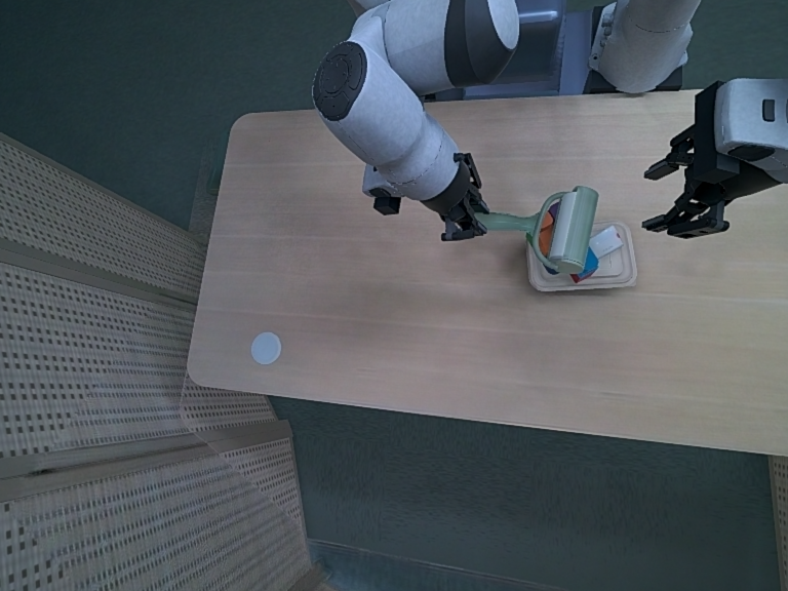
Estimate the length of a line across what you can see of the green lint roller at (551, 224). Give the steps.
Real span ~ 15.0 cm
Endpoints: (489, 212), (590, 233)
Span in the image = sqrt((590 - 489)**2 + (233 - 212)**2) = 103 px
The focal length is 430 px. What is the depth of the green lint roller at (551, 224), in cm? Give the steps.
Distance = focal length * real span / span in the image = 430 * 15.0 / 103 = 62.6 cm
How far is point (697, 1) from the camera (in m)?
0.711
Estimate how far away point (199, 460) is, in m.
1.128
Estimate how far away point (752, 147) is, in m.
0.379
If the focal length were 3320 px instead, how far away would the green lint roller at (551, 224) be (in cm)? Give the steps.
Distance = focal length * real span / span in the image = 3320 * 15.0 / 103 = 483.5 cm
